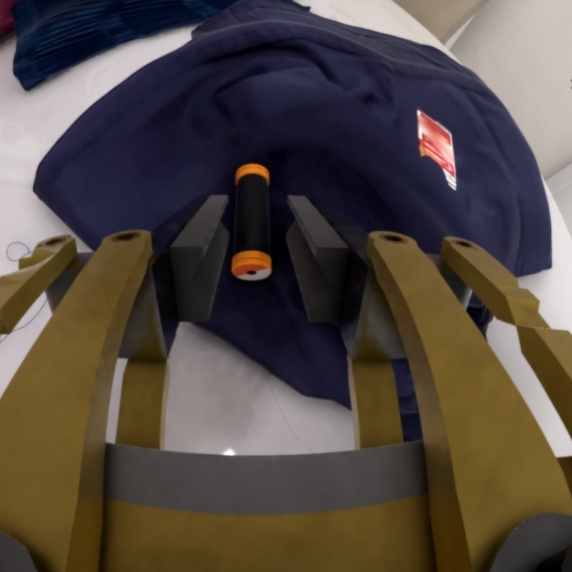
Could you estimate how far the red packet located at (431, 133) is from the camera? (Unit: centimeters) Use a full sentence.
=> The distance from the camera to the red packet located at (431, 133) is 16.0 cm.
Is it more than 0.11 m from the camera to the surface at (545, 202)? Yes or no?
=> Yes.
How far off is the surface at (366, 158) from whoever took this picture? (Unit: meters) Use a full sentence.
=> The surface at (366, 158) has a depth from the camera of 0.144 m.
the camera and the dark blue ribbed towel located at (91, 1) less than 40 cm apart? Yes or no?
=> Yes.
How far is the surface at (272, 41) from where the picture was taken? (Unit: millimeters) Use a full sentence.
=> In this image, the depth of the surface at (272, 41) is roughly 146 mm.
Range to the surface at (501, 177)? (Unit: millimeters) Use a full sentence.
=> The surface at (501, 177) is at a depth of 180 mm.
